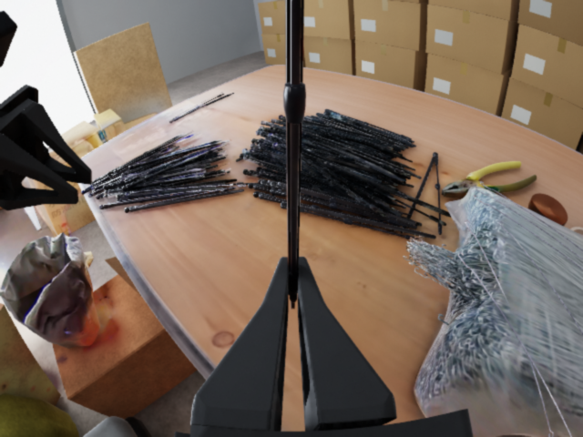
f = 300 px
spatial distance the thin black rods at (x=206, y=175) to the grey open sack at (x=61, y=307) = 405 millimetres
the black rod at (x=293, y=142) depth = 77 millimetres
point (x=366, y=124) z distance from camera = 503 millimetres
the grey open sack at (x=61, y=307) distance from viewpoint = 448 millimetres
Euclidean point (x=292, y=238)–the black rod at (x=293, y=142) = 37 millimetres
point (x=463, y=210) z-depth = 287 millimetres
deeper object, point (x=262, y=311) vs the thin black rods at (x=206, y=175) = The thin black rods at (x=206, y=175)
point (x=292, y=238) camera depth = 102 millimetres
